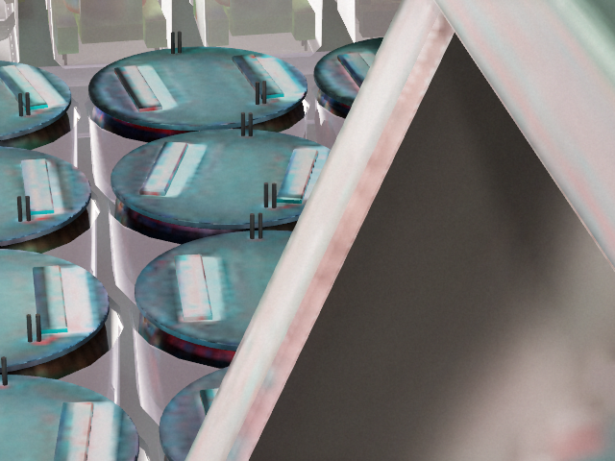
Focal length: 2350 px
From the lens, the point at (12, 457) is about 47.0 centimeters away.
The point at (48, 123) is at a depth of 63.3 centimeters.
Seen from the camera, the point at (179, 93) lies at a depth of 65.1 centimeters.
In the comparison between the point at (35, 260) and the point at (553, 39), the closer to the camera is the point at (553, 39).
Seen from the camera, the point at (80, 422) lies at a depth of 48.1 centimeters.
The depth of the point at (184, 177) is 59.9 centimeters.
